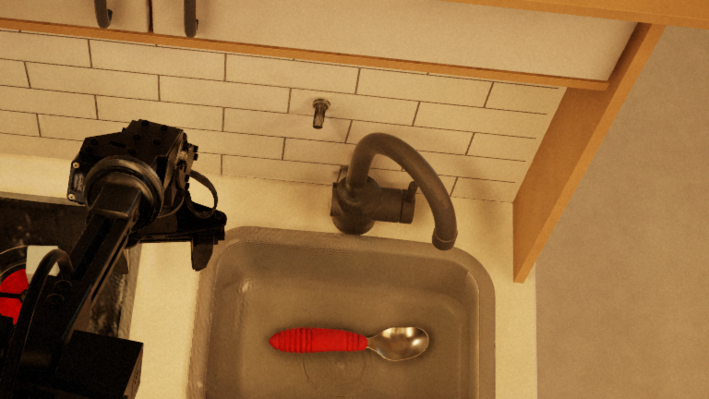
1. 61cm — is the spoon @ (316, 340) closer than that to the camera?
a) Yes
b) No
b
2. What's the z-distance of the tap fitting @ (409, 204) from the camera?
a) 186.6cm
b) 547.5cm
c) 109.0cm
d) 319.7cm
c
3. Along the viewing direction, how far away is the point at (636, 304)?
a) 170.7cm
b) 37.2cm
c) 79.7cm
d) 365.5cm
a
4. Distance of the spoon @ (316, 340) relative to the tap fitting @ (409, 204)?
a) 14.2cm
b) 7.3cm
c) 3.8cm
a
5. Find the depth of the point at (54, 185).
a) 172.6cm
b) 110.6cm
b
